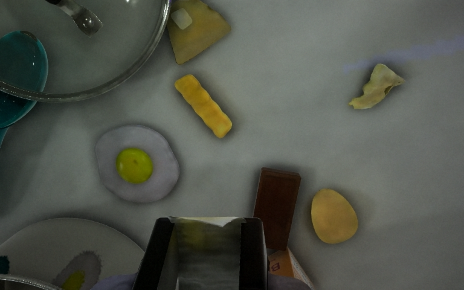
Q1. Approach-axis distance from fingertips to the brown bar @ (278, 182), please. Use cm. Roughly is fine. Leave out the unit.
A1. 15

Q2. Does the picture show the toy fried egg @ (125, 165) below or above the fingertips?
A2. above

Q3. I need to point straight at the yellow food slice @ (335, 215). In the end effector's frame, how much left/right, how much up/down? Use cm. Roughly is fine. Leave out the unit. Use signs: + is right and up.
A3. [+9, -8]

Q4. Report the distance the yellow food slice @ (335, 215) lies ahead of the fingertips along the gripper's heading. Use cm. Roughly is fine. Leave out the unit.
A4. 14

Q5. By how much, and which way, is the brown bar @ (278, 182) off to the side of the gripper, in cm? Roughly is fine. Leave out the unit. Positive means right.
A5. +5

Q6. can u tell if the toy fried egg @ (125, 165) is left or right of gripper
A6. left

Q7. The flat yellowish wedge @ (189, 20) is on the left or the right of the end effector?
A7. left

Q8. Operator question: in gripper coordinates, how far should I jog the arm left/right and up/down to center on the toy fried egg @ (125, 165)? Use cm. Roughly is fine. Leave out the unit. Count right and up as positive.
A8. [-8, -4]

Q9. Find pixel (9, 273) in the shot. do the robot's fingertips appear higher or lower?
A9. higher

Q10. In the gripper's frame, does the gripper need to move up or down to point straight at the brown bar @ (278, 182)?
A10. down

